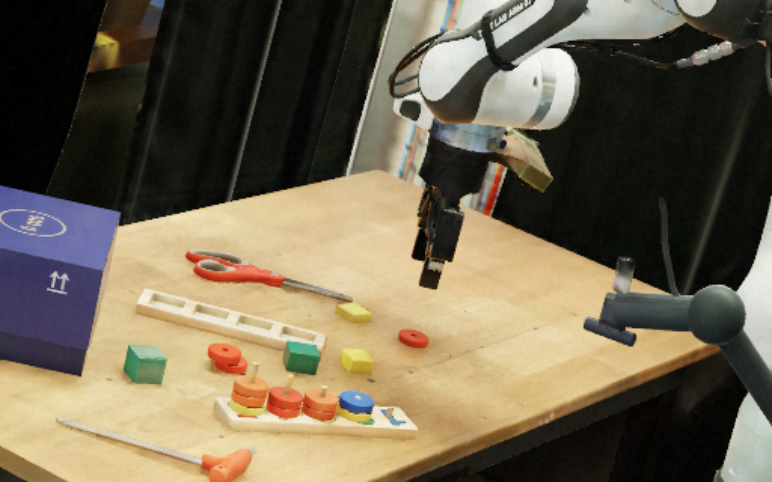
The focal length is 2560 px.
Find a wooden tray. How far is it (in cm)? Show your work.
Location: (270, 338)
Edge pixels: (139, 300), (323, 347)
Apparent size = sqrt((323 - 139)^2 + (347 - 300)^2) = 190 px
Physical size ≈ 21.3 cm
Depth = focal length * physical size / apparent size = 2560 * 21.3 / 190 = 287.0 cm
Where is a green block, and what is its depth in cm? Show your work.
Location: (305, 363)
Edge pixels: (283, 355), (319, 360)
Apparent size = sqrt((319 - 283)^2 + (360 - 355)^2) = 36 px
Physical size ≈ 4.0 cm
Depth = focal length * physical size / apparent size = 2560 * 4.0 / 36 = 284.4 cm
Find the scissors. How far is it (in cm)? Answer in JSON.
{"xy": [211, 270], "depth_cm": 304.0}
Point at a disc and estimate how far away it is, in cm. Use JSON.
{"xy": [323, 402], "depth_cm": 265.2}
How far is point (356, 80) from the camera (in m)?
3.580
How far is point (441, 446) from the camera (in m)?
2.704
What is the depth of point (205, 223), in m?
3.205
